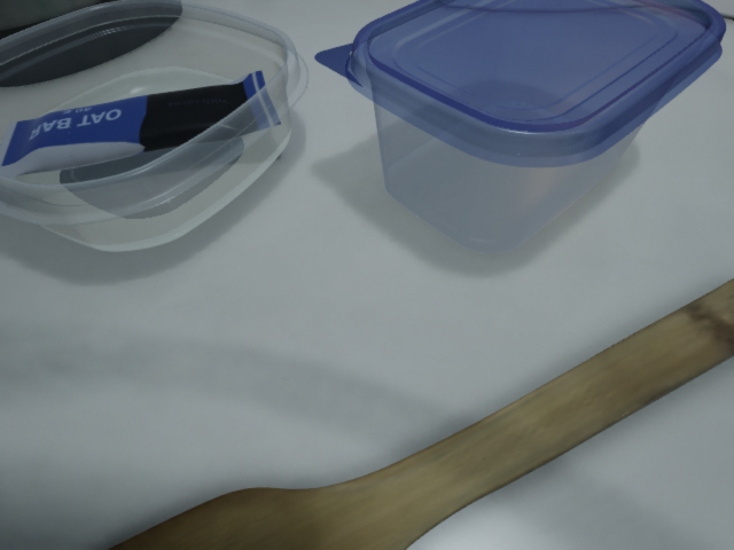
**Find the distance between the wooden spatula near (568, 421) and the camera. Measure in centimetres.**
Its depth is about 14.6 cm.

**What distance is the surface at (49, 169) from the camera at? Measure in centimetres.**
Estimated at 22.2 cm.

**Between the surface at (288, 301) and the surface at (679, 115), how much farther out is the latter? Measure in centimetres.**
Just about 8.4 cm.

**What's the camera depth reading for the surface at (377, 353)? Measure in centimetres.**
Roughly 17.3 cm.

**How much distance separates the camera from the surface at (504, 323)? Measure in centimetres.**
Roughly 18.0 cm.

**Say whether the surface at (345, 246) is located less than 10 cm from the camera that shot this.**
no

